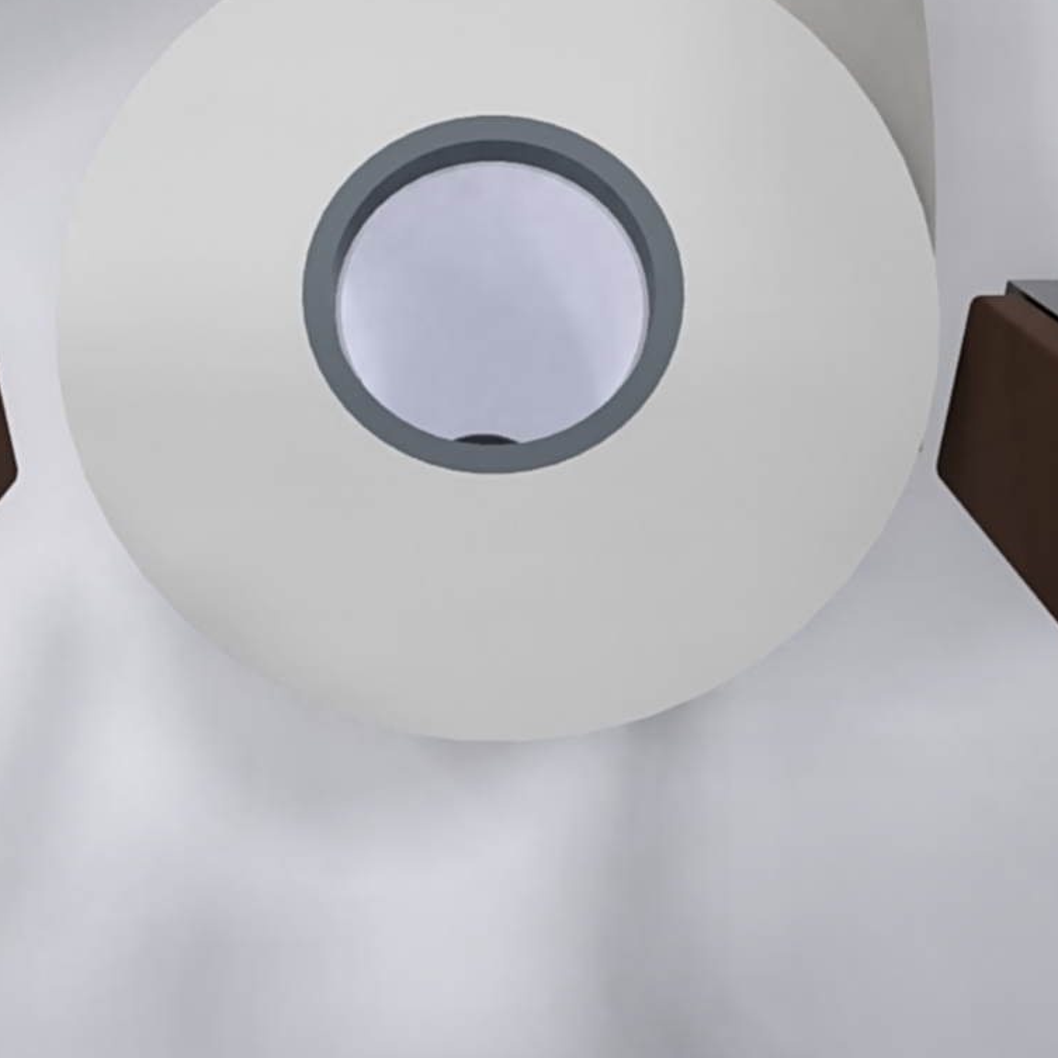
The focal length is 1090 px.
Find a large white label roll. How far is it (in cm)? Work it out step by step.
Pixel: (756, 139)
Edges: (54, 312), (935, 212)
Size in the image = sqrt((935 - 54)^2 + (312 - 212)^2) = 887 px
Actual size: about 6.3 cm
Depth = focal length * actual size / size in the image = 1090 * 6.3 / 887 = 7.7 cm
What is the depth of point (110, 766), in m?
0.154
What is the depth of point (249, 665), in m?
0.072
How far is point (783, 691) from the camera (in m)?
0.153
